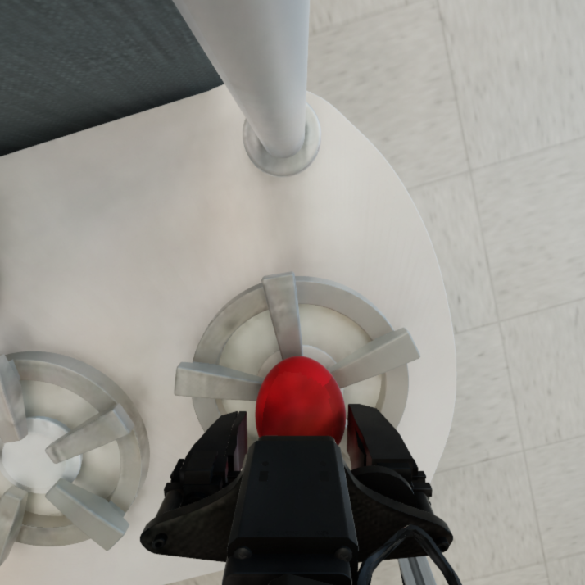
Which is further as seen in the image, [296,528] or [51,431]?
[51,431]

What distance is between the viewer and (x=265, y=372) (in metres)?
0.220

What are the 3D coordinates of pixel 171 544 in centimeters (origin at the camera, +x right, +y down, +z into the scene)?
(-4.0, 8.4, 12.5)

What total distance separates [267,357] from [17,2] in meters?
0.184

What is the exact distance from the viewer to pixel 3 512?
0.228m

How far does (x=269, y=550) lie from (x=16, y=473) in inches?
9.15

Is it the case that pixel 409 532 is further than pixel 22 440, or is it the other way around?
pixel 22 440

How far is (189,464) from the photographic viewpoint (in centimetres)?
14.2

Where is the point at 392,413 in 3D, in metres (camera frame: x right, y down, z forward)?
(0.061, 0.074, 0.226)

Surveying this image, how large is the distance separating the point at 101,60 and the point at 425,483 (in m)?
0.219

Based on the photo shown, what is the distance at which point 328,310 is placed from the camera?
221 mm

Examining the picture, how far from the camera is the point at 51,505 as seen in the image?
251 mm

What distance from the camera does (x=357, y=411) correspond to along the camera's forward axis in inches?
6.92

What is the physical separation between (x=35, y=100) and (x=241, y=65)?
0.167 m

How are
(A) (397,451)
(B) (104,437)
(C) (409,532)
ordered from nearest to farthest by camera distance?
(C) (409,532)
(A) (397,451)
(B) (104,437)

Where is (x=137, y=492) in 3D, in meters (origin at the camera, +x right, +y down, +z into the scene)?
(-0.098, 0.127, 0.239)

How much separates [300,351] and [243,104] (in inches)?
5.28

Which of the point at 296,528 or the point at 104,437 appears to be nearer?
the point at 296,528

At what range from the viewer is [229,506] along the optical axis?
4.81 inches

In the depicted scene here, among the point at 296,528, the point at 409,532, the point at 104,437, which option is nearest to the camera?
the point at 296,528

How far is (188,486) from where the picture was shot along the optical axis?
13.8 centimetres

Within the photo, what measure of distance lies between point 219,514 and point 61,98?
0.664ft

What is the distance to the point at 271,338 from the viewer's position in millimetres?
223
